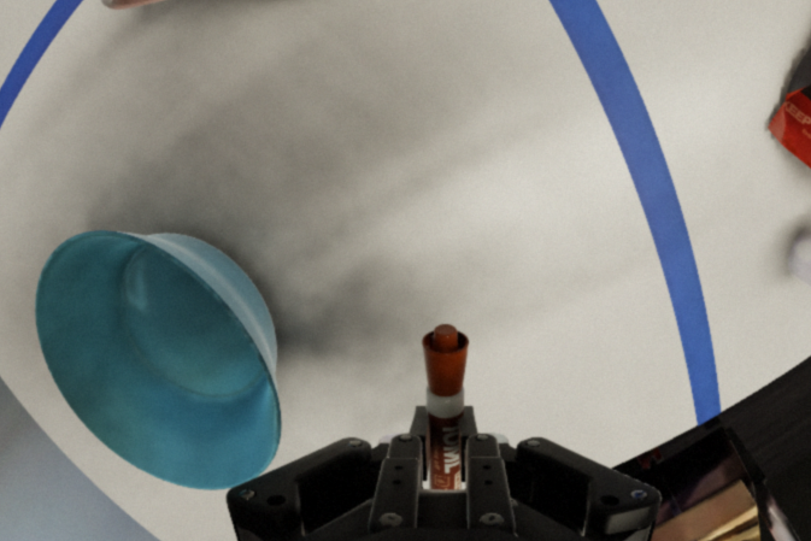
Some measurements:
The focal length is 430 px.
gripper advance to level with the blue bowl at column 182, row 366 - 6 centimetres
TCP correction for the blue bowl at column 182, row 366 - 19 centimetres to the left; 1 centimetre up
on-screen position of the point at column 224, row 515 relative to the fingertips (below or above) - below
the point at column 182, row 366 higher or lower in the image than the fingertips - higher
